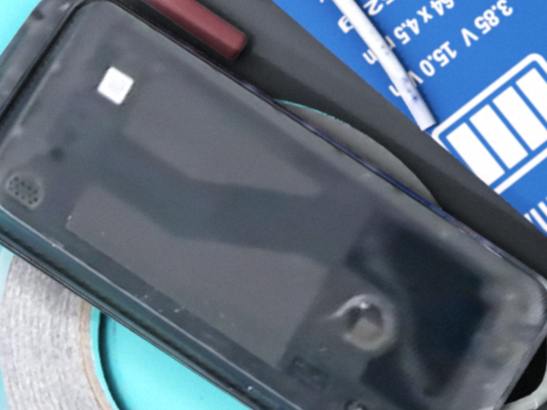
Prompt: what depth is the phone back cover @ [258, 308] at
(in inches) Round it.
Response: The depth is 22 inches.

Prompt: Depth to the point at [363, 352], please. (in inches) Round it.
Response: 22 inches.

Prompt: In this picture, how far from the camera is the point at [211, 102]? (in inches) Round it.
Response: Depth: 23 inches.

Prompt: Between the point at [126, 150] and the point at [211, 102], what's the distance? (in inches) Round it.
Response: It comes to 1 inch.

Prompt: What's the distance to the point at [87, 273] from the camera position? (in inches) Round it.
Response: Maybe 22 inches.

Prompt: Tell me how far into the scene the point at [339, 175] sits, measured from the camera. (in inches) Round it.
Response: The camera is 23 inches from the point at [339, 175].

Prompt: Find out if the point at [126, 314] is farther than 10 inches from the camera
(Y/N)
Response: Y.

